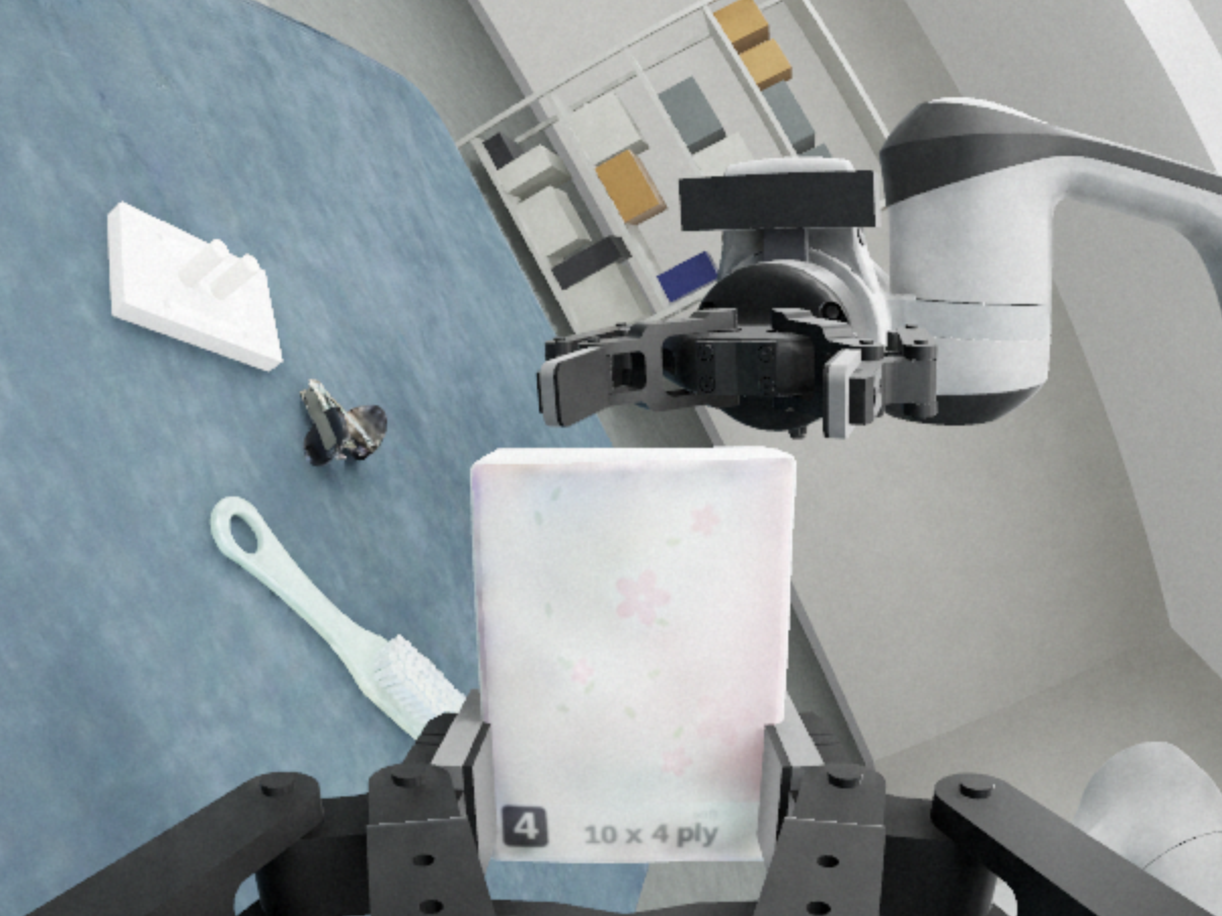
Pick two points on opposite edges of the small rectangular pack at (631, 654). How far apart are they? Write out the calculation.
True size ≈ 5.1 cm
Endpoints: (478, 656), (788, 653)
Size in the image = √((788 − 478)² + (656 − 653)²) = 310 px
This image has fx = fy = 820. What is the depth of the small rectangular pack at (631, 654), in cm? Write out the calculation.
Depth = focal length × true size / size in the image = 820 × 5.1 / 310 = 13.5 cm
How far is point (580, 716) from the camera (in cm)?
13.3
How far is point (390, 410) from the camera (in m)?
0.483
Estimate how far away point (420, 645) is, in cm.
40.8
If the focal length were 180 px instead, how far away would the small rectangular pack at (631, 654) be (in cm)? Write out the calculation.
Depth = focal length × true size / size in the image = 180 × 5.1 / 310 = 3.0 cm
